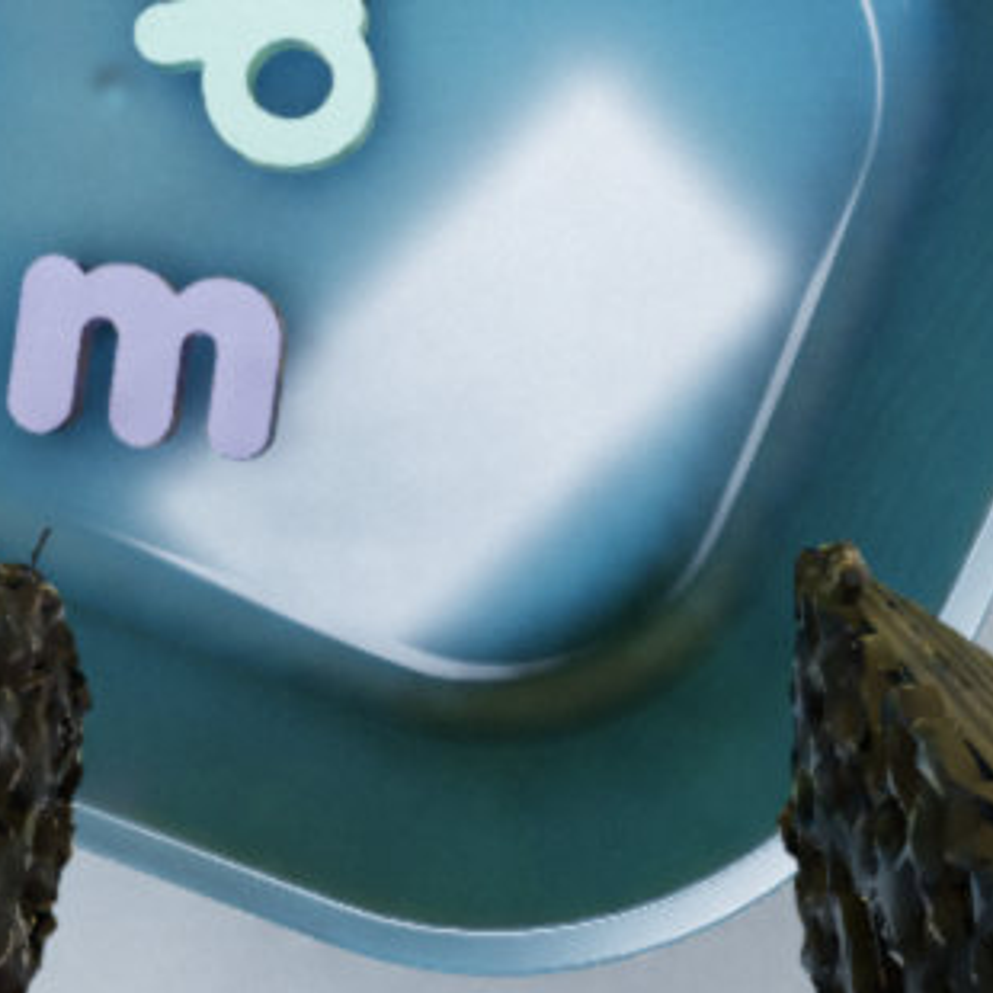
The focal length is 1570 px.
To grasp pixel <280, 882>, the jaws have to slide left.
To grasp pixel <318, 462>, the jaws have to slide left.
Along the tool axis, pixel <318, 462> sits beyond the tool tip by 11 cm.
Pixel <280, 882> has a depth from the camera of 17 cm.
